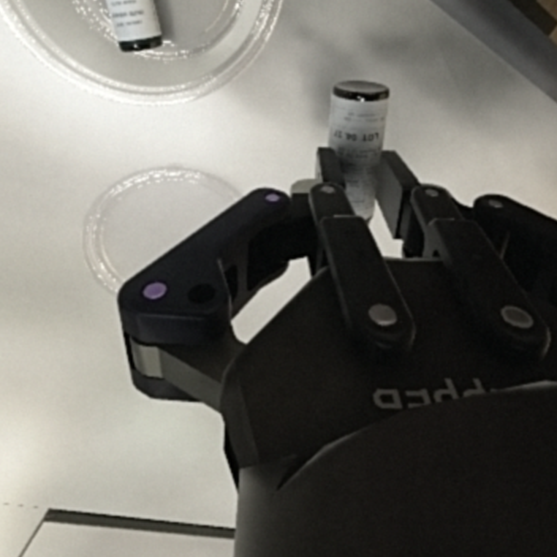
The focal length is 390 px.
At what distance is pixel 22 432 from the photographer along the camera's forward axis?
400 mm

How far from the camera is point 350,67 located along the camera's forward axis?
0.748ft

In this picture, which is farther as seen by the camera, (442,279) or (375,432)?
(442,279)

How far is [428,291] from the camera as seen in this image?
0.092 meters

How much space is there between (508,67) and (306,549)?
0.312m

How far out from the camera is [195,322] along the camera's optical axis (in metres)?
0.085

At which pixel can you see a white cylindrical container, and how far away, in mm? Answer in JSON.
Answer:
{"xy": [135, 19], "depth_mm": 173}

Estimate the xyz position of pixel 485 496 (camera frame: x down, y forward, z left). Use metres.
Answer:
(0.017, 0.041, -0.018)

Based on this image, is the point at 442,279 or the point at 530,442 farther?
the point at 442,279

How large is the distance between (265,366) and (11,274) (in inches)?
11.20

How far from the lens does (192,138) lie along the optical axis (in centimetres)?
24.6

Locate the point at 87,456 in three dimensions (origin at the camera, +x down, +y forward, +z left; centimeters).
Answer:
(13.9, 43.6, 17.2)

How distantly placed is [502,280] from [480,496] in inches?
2.25

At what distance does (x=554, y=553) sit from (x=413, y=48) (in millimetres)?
267

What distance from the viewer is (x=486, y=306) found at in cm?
8.1

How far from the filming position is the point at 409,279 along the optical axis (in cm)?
9.5

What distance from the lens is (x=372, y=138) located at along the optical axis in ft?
0.481
